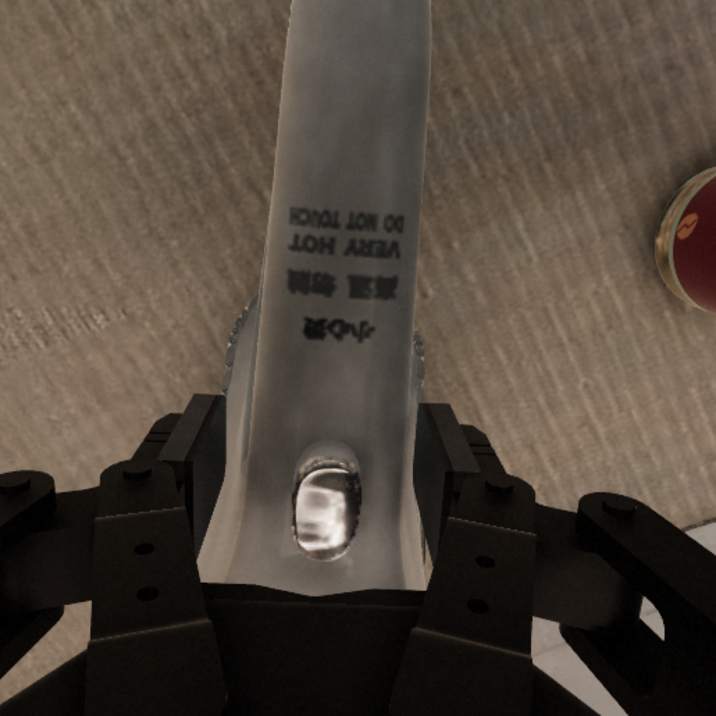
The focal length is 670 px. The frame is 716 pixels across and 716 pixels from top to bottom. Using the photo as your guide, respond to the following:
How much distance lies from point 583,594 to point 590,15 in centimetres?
19.9

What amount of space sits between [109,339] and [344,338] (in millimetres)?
160

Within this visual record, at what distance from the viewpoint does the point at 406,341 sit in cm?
12.6

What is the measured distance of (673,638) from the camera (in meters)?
0.092

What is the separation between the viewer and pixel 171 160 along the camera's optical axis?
23.3cm

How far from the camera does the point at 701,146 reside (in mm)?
242

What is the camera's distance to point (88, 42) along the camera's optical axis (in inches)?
8.71

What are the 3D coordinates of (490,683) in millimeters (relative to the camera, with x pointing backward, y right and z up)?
(-63, 12, -30)

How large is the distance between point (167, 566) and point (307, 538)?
42 millimetres

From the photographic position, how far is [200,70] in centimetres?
22.6

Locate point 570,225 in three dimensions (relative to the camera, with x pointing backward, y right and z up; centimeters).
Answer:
(-24.7, 7.8, 4.9)

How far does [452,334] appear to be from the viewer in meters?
0.257

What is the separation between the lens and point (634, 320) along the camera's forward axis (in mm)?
259

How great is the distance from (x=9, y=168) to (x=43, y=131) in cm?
1.9

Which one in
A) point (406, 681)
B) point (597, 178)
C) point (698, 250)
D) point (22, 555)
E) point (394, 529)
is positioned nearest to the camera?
point (406, 681)

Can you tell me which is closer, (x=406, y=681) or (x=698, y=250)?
(x=406, y=681)

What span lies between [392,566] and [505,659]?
2.89 inches

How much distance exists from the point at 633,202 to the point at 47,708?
0.789 ft

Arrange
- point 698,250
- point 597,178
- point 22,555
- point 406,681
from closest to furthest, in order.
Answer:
1. point 406,681
2. point 22,555
3. point 698,250
4. point 597,178

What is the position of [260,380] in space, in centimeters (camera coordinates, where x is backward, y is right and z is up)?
(-12.7, -1.9, -0.4)

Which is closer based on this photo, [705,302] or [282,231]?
[282,231]

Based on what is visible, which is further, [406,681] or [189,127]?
[189,127]

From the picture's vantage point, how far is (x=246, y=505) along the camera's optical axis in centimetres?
13.6
